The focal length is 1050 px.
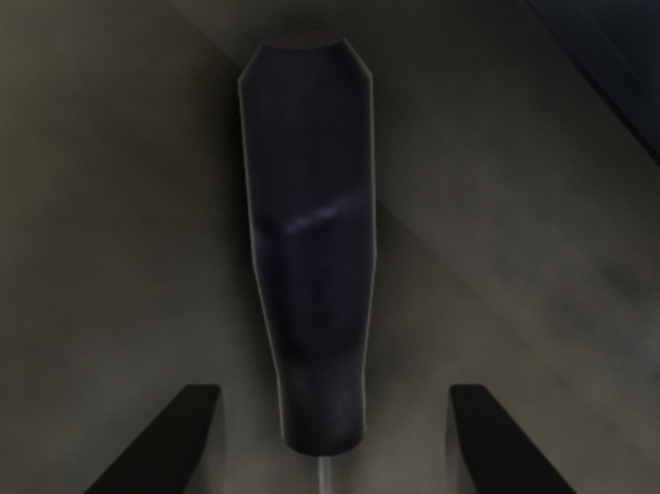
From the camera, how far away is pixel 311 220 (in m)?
0.126

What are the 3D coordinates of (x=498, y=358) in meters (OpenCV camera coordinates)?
(0.026, 0.017, 0.161)

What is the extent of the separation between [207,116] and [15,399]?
1.86 inches

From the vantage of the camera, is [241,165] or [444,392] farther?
[444,392]

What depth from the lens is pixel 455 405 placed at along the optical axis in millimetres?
115

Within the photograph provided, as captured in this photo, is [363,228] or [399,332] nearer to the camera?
[363,228]

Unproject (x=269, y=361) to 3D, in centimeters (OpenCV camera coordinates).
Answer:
(-0.9, 1.7, 15.1)

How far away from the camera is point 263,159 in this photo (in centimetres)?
12.5

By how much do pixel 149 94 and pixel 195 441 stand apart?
46 millimetres

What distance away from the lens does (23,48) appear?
0.413 ft

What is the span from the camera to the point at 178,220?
0.139 meters

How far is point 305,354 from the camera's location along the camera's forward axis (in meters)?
0.135

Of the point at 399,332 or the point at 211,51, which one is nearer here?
the point at 211,51

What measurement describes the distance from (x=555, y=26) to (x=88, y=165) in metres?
0.072

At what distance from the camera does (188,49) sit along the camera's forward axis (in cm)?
13.0

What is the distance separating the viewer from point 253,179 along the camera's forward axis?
128mm
